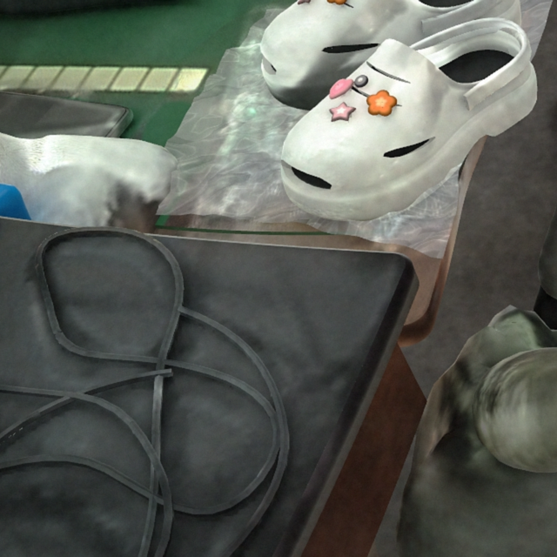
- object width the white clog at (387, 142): 11.4 cm.
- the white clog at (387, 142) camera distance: 100.9 cm.
